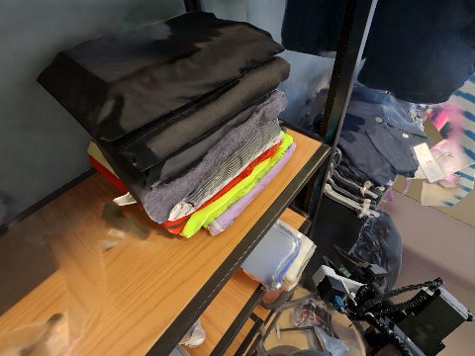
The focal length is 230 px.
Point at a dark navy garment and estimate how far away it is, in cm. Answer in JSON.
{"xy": [369, 133], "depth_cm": 64.7}
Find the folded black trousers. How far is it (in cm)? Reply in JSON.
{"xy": [144, 87], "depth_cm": 23.3}
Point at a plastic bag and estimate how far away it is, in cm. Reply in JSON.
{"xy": [330, 341], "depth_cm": 109.5}
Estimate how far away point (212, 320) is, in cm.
53.4
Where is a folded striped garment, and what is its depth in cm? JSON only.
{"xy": [272, 130], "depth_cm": 37.2}
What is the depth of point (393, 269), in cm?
127.4
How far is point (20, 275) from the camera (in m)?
0.316
